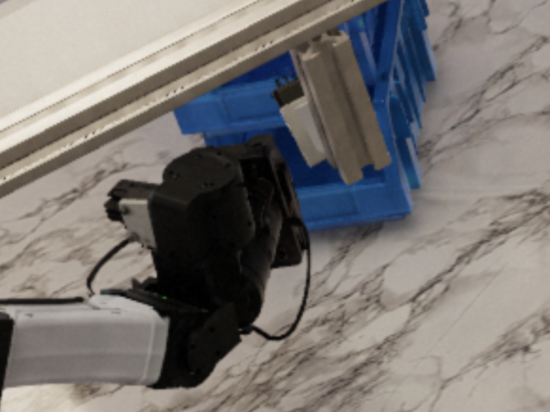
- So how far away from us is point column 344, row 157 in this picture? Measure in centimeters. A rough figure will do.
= 268
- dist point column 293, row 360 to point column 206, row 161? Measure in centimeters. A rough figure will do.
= 36
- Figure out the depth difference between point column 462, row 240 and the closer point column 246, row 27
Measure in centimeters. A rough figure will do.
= 104
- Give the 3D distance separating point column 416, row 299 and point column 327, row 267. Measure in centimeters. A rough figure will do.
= 10
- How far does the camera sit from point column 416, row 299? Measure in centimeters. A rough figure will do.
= 361
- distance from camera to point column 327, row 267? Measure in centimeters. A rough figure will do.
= 367
